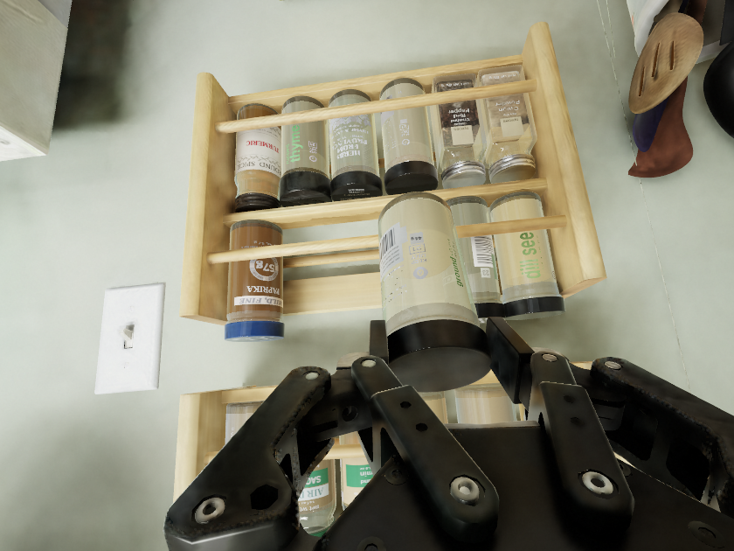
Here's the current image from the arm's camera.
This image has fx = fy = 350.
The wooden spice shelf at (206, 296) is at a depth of 12 inches.
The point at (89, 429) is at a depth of 15 inches.
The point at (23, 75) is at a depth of 14 inches.
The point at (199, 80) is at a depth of 13 inches.
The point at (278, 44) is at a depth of 18 inches.
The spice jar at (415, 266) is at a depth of 7 inches.
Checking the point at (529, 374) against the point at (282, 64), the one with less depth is the point at (529, 374).
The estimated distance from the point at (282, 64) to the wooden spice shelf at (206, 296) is 13 inches.
